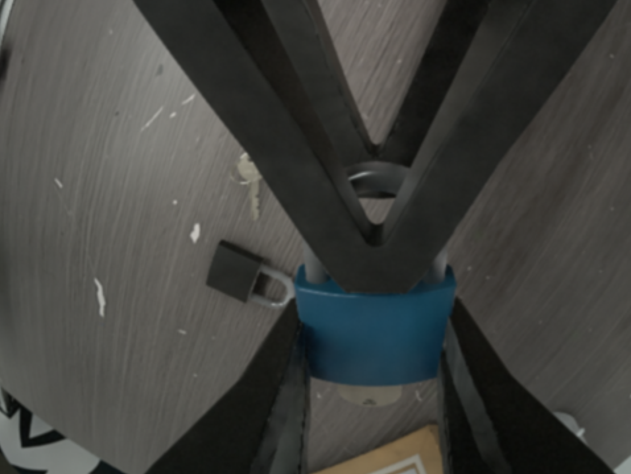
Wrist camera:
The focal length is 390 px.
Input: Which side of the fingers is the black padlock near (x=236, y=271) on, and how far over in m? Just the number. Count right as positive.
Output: -0.078
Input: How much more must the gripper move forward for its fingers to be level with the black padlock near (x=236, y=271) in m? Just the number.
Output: 0.081
